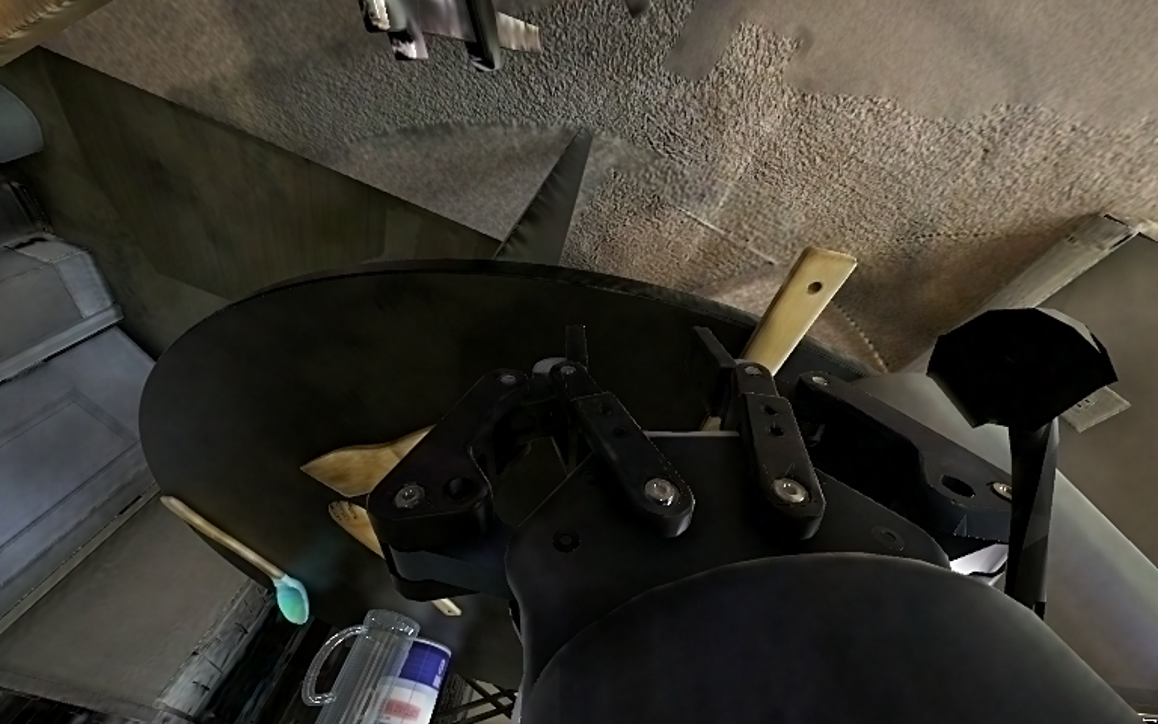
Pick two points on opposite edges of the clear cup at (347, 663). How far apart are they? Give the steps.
Actual span ≈ 12.6 cm
Opposite edges: (319, 651), (394, 684)
Span in pixels = √((394 − 319)² + (684 − 651)²) = 82 px
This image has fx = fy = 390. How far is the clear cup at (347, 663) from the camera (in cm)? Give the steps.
Distance = focal length × actual span / span in pixels = 390 × 12.6 / 82 = 59.9 cm
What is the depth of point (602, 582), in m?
0.065
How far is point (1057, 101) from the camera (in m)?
0.697
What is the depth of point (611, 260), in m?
1.007
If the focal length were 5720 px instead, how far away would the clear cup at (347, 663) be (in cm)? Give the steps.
Distance = focal length × actual span / span in pixels = 5720 × 12.6 / 82 = 878.9 cm
